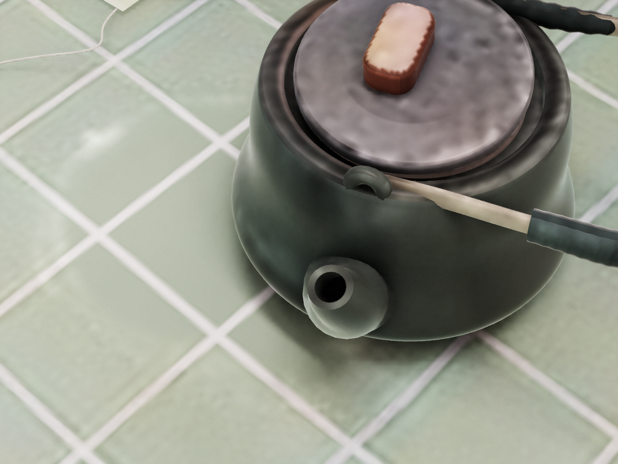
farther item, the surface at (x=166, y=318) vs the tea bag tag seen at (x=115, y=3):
The tea bag tag seen at (x=115, y=3).
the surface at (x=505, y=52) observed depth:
12.9 inches.
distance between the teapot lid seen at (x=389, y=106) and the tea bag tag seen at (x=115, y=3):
6.0 inches.
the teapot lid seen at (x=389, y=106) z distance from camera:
12.7 inches.
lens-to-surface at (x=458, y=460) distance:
13.4 inches.
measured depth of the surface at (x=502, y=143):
12.8 inches.
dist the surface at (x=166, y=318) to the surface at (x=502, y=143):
4.2 inches.
